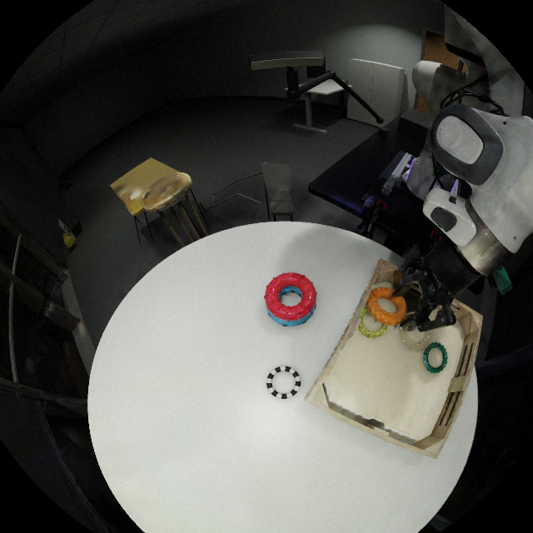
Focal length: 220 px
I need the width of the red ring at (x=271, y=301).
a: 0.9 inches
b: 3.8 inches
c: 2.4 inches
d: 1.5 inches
b
